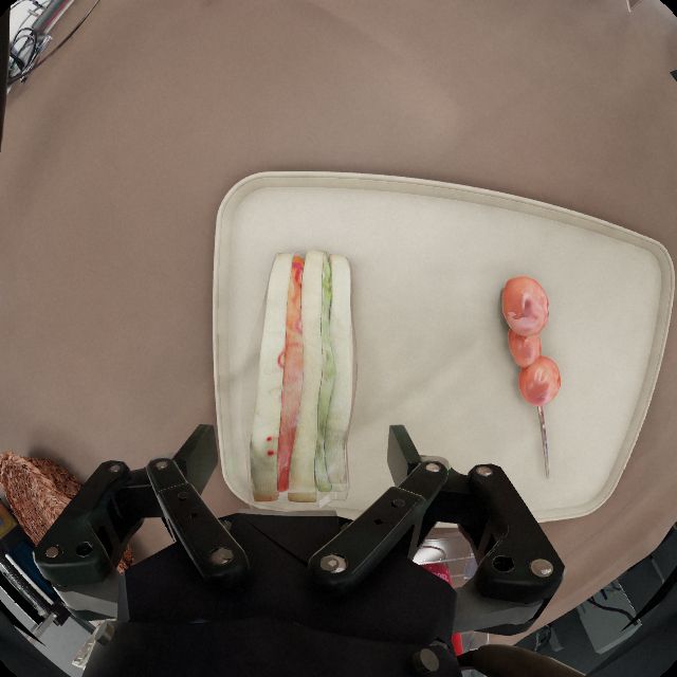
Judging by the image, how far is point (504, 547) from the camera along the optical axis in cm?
6.3

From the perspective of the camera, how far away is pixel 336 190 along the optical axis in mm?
199

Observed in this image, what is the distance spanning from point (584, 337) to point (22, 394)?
641mm

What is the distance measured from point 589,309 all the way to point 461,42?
234 millimetres

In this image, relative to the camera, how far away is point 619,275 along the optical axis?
7.32 inches

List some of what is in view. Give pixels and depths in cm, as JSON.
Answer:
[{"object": "meat skewer", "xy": [543, 376], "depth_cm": 18.6}, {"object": "sandwich", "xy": [306, 354], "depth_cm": 16.2}]

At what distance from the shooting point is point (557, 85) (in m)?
0.16

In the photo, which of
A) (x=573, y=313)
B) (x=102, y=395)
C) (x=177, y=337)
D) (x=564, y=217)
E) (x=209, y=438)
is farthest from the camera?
(x=102, y=395)

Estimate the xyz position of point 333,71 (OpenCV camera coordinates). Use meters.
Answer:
(-0.004, -0.199, 0.182)

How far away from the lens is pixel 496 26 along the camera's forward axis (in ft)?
0.51

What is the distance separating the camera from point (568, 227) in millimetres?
185

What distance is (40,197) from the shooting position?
0.23 m

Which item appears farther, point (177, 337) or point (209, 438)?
point (177, 337)

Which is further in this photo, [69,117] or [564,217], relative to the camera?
[69,117]

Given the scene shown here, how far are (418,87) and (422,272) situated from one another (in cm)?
14.1

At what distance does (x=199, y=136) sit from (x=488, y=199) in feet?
0.72

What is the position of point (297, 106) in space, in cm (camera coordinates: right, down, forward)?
(-3.0, -16.9, 19.1)

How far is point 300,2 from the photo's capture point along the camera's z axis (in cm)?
16.6
